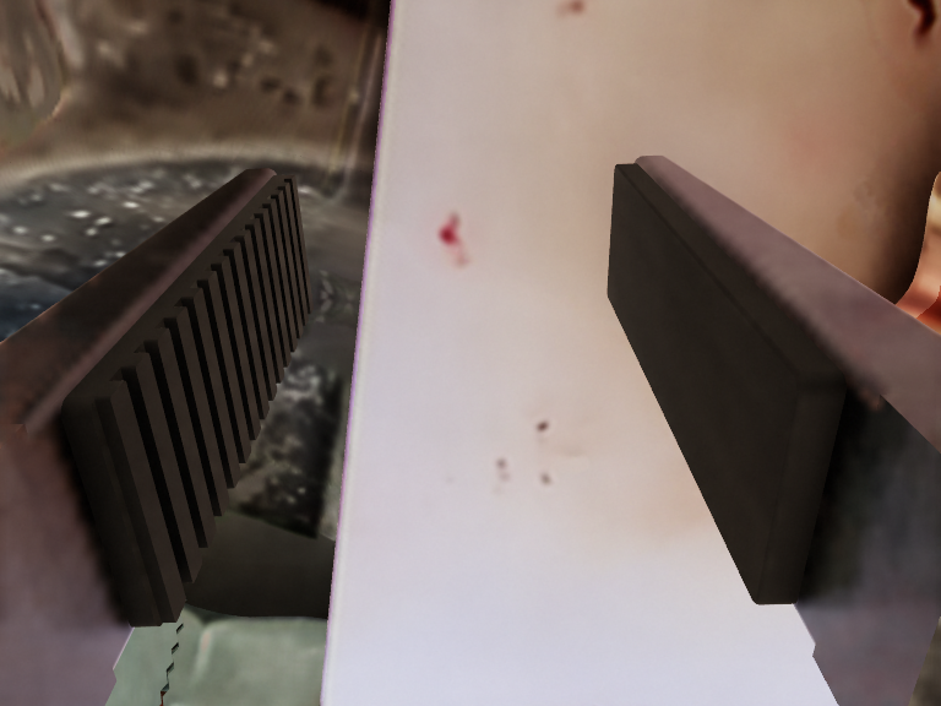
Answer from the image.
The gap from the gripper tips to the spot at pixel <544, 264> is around 0.063 m.
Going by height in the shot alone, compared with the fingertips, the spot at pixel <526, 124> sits higher.
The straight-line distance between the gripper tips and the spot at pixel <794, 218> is 0.095 m.
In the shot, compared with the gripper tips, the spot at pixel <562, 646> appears lower.
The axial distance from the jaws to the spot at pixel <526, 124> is 0.060 m.
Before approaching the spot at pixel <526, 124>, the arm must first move 0.015 m to the right and 0.006 m up.
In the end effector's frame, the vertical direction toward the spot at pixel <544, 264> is down.
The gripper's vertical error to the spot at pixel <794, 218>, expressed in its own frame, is 0.015 m down.
